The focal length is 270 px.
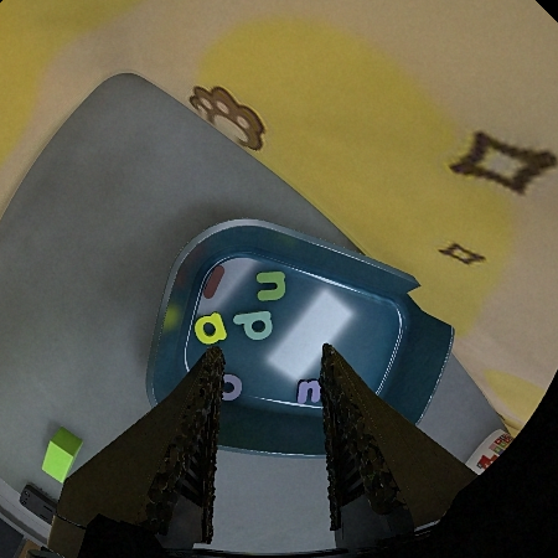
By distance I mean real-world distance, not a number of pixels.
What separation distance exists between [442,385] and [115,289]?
407mm

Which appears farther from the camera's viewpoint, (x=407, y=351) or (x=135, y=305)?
(x=407, y=351)

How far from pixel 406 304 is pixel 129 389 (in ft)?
0.950

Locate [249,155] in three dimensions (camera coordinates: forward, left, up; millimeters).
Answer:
(222, 26, 111)

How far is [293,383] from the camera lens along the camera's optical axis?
0.243m

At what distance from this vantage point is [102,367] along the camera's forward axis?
20.2cm

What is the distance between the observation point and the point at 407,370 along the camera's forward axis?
0.828 ft

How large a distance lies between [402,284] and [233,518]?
1.153ft

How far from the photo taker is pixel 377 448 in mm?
49

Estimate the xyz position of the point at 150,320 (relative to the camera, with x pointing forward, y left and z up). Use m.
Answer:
(0.211, 0.111, -0.036)

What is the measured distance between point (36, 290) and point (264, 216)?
0.768 ft

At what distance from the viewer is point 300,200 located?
0.774ft

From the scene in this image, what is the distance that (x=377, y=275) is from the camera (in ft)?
0.684

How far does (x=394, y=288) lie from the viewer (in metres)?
0.232

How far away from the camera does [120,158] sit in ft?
0.634

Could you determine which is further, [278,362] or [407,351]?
[407,351]
